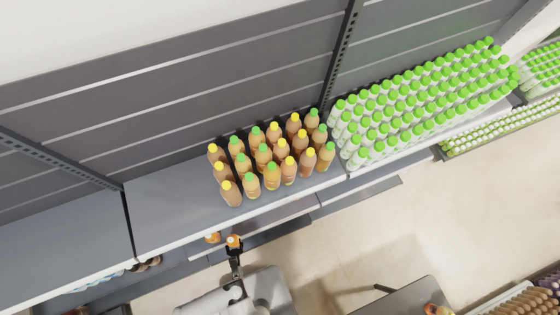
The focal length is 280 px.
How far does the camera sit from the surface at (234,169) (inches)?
45.6
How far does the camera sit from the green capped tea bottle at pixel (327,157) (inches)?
39.8
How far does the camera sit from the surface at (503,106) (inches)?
51.2
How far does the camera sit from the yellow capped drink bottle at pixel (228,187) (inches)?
35.7
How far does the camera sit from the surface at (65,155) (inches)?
32.1
